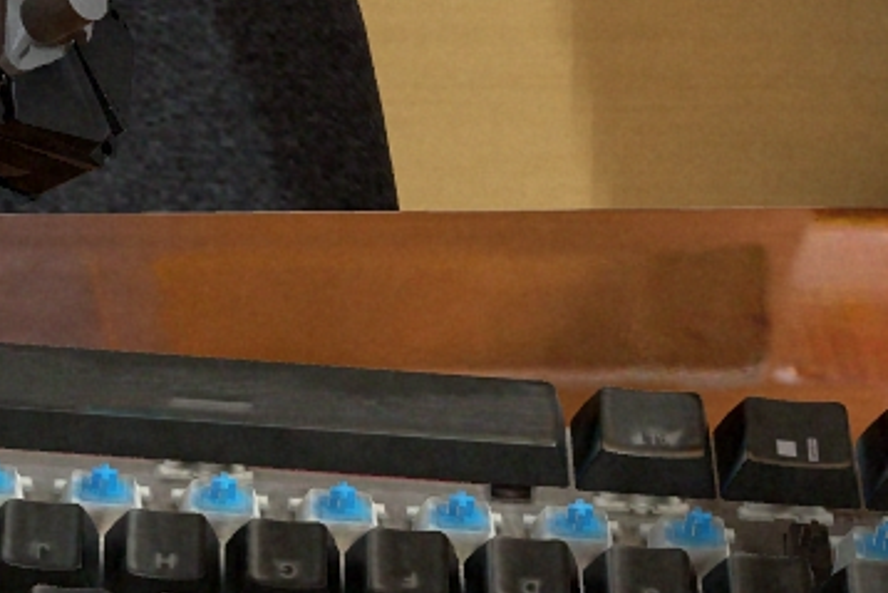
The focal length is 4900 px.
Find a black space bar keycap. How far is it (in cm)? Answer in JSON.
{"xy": [313, 413], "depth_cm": 80.0}
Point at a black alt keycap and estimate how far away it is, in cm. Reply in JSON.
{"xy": [668, 432], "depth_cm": 80.3}
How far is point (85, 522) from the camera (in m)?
0.775
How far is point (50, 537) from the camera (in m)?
0.772
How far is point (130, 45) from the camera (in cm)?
70.8
